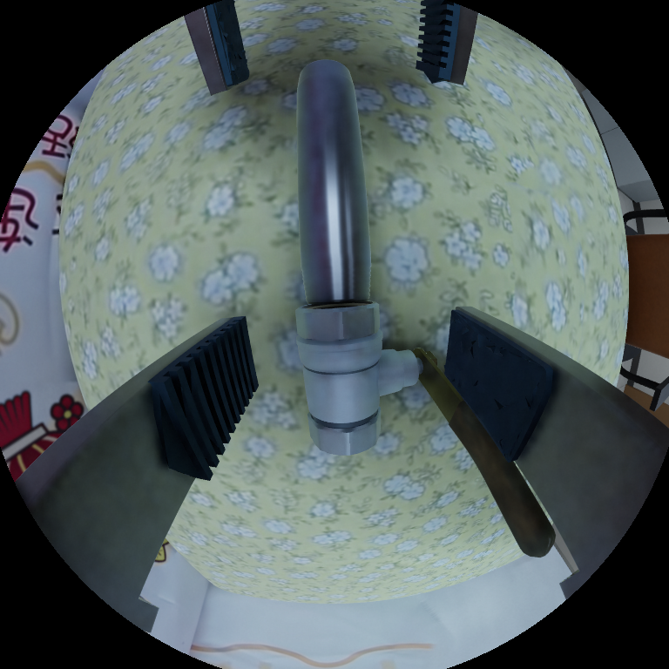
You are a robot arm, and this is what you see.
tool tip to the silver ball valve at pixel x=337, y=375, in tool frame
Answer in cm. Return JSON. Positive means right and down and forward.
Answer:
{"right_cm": -0.3, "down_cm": 2.0, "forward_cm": 2.0}
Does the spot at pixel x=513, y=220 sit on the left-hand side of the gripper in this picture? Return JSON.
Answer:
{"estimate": false}
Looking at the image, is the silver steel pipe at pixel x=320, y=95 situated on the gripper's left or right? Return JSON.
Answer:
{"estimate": "left"}
